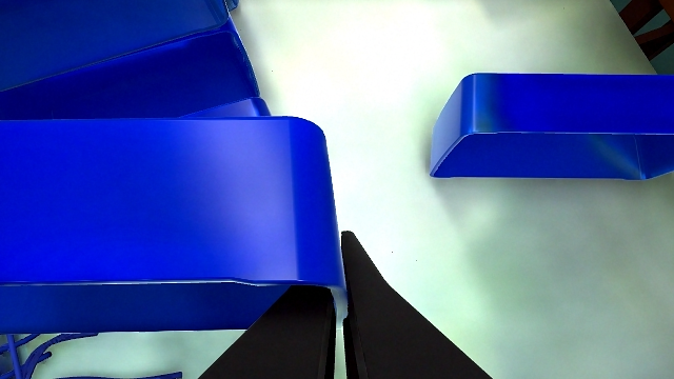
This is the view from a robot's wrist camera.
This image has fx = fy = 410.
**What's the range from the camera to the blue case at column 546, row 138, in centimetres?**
Around 26.1 centimetres.

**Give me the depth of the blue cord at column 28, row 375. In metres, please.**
Estimated at 0.229 metres.

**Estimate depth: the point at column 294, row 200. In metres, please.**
About 0.068 metres from the camera.

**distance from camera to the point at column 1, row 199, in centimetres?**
I'd estimate 6.8 centimetres.

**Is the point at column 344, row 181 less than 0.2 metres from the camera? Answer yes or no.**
no

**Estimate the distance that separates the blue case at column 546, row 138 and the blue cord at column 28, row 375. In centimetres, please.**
It comes to 33.7 centimetres.

